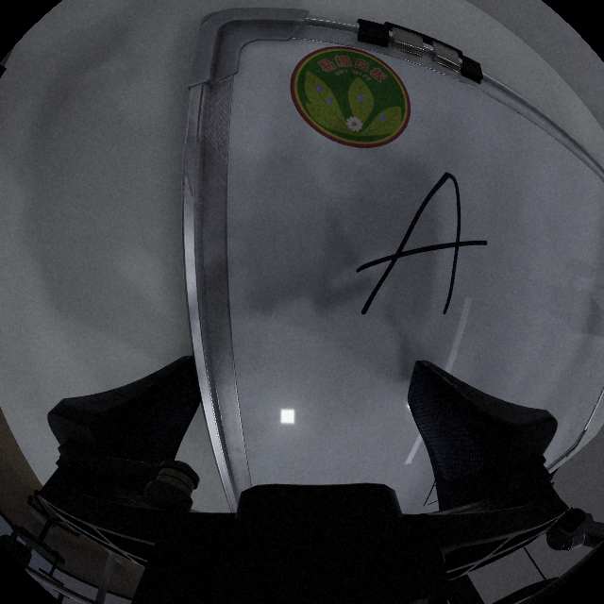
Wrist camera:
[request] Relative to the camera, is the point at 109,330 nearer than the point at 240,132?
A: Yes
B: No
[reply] B
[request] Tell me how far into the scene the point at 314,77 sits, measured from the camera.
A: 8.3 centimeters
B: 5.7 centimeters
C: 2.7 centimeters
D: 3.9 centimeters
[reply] A
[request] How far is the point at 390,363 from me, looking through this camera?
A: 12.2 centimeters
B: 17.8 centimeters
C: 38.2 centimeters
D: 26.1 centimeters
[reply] A
